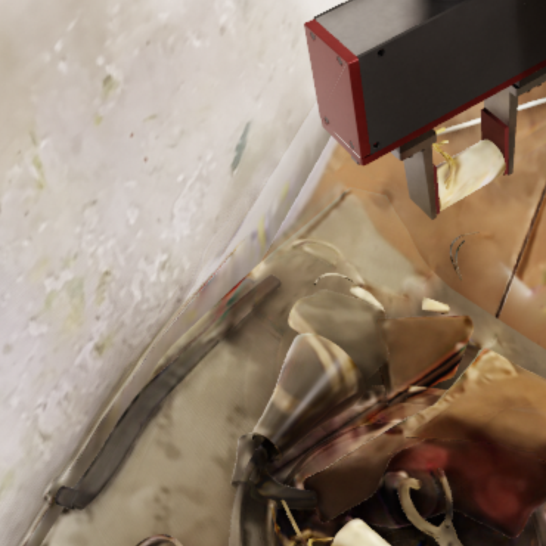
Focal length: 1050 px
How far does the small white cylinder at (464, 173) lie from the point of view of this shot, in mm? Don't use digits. six hundred thirty-seven millimetres
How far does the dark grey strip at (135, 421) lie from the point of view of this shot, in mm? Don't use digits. seven hundred seventy-two millimetres
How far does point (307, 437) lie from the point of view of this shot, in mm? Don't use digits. six hundred ninety-nine millimetres
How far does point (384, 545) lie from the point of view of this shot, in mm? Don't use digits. six hundred fifty-one millimetres
